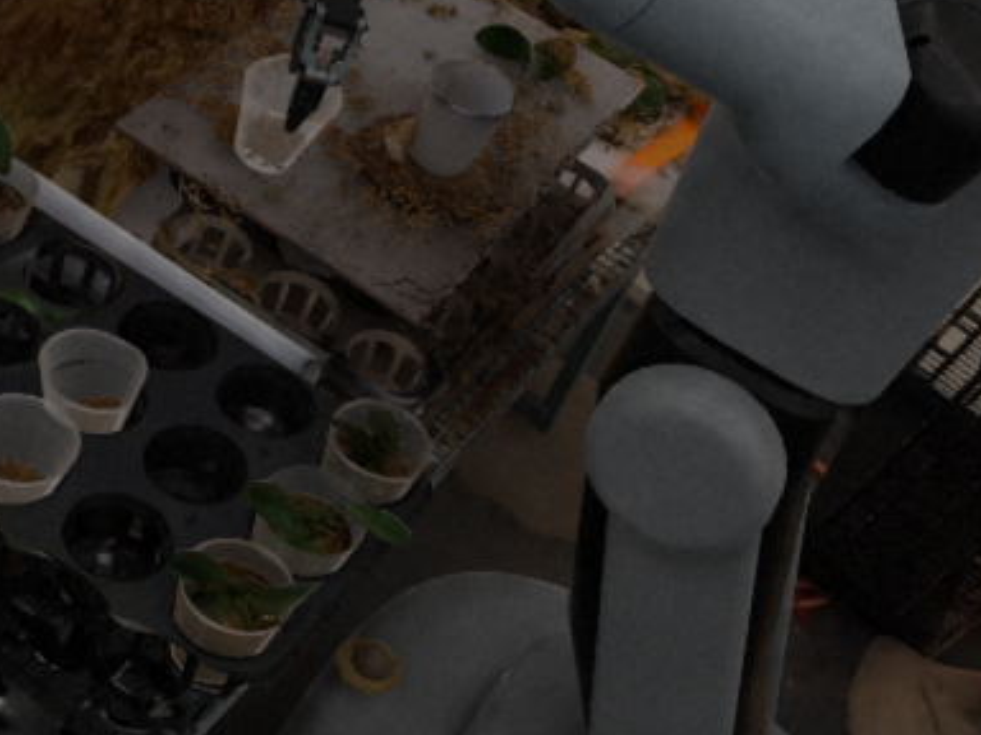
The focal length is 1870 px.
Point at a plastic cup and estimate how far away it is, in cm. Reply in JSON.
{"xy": [261, 93], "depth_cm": 146.2}
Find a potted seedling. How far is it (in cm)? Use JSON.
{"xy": [289, 501], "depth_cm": 125.9}
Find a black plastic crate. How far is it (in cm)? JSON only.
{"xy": [928, 470], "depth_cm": 220.6}
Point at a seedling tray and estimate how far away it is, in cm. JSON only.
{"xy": [47, 636], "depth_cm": 120.7}
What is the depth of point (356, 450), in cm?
134.2
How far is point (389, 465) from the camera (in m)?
1.340
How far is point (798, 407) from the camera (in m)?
1.320
